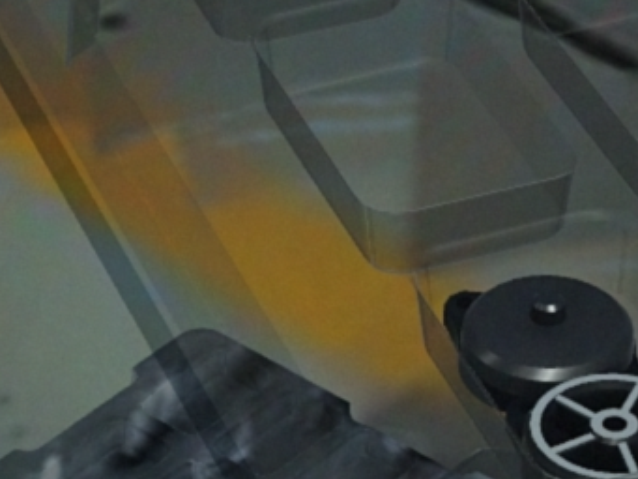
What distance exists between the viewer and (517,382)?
0.410 metres

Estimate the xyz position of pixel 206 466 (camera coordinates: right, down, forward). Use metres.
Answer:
(-0.037, 0.074, 1.271)

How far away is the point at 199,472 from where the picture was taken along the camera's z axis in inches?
50.15

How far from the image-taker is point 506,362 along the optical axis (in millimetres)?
410

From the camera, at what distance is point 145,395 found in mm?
1301

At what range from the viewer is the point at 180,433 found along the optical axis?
4.213 ft

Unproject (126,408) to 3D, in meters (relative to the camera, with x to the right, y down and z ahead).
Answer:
(-0.064, 0.056, 1.295)

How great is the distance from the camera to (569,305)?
0.417m

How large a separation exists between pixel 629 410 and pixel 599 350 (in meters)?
0.011

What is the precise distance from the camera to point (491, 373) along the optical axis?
41.2 cm

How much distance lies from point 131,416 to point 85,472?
0.025 meters

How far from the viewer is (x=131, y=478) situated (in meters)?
1.282

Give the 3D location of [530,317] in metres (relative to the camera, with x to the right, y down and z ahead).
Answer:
(0.023, 0.008, 0.415)

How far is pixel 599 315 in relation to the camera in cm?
41.6
